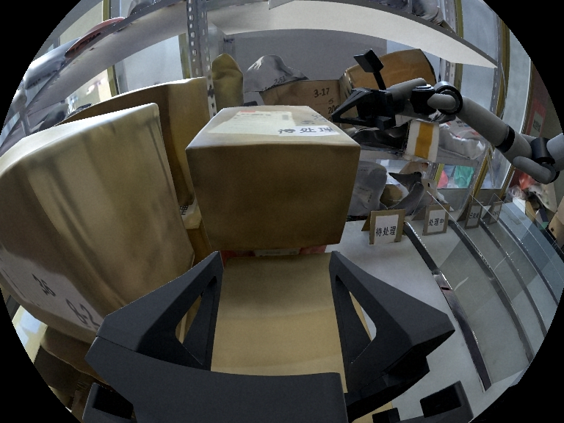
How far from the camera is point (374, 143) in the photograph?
49.0cm

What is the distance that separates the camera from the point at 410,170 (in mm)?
914

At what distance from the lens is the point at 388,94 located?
25.7 cm

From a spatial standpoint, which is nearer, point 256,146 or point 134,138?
point 134,138

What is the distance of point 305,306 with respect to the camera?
172 mm

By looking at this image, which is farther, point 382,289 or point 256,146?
point 256,146

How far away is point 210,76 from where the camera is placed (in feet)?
1.26

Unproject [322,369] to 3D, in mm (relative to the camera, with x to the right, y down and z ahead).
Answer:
(31, 121, 119)

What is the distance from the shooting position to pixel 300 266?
0.713 feet

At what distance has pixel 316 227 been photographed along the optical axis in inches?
7.66

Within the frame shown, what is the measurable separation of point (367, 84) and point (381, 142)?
179mm

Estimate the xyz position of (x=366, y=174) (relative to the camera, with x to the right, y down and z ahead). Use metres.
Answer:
(0.321, -0.142, 0.715)

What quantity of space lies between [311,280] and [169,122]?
21.2 centimetres

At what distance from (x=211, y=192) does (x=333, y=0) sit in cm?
51.7

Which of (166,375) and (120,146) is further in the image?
(120,146)

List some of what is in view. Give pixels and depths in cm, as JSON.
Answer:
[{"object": "grey metal shelf rack", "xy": [211, 10], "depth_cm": 28.2}, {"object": "brown cardboard parcel", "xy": [261, 169], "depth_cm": 15.0}]

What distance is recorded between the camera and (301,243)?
205 mm

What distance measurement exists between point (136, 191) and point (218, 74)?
0.48 meters
